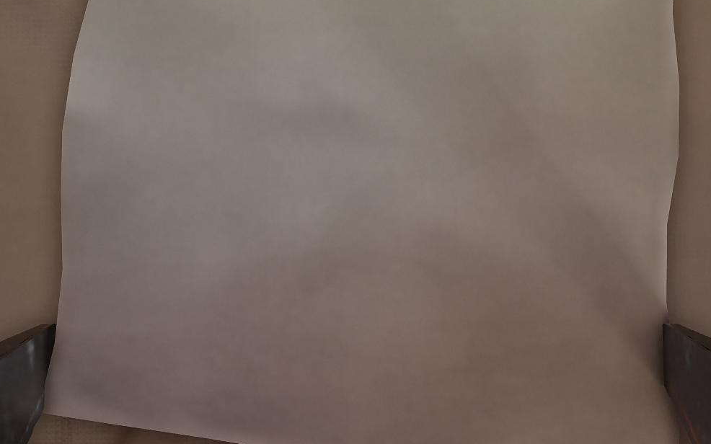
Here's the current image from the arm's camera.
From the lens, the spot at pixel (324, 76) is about 124 mm away.
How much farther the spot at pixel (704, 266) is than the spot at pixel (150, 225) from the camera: 29 mm.
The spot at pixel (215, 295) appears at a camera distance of 121 mm.
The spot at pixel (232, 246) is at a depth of 122 mm.
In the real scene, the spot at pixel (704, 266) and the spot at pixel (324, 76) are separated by 78 mm, point to point.
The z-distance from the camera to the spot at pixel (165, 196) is 123 mm.
